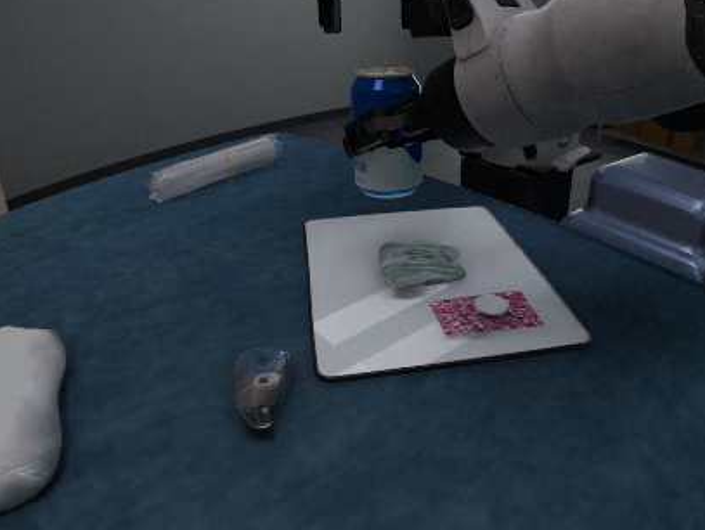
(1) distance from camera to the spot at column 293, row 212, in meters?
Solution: The distance between the camera and the spot at column 293, row 212 comes out to 0.678 m.
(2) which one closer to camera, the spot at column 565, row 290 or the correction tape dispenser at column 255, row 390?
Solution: Of the spot at column 565, row 290 and the correction tape dispenser at column 255, row 390, the camera is closer to the correction tape dispenser at column 255, row 390.
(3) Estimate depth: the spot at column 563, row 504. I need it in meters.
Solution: In camera coordinates, the spot at column 563, row 504 has a depth of 0.266 m.
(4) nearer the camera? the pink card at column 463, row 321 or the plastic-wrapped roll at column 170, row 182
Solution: The pink card at column 463, row 321 and the plastic-wrapped roll at column 170, row 182 differ in depth, and the closer of them is the pink card.
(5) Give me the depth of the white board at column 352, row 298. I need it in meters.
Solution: From the viewpoint of this photo, the white board at column 352, row 298 is 0.474 m away.
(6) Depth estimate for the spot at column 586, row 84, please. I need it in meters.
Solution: From the lens, the spot at column 586, row 84 is about 0.256 m away.
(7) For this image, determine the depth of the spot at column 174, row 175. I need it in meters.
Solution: Seen from the camera, the spot at column 174, row 175 lies at a depth of 0.754 m.
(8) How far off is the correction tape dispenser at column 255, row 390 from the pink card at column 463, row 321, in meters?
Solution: The correction tape dispenser at column 255, row 390 lies at a distance from the pink card at column 463, row 321 of about 0.179 m.
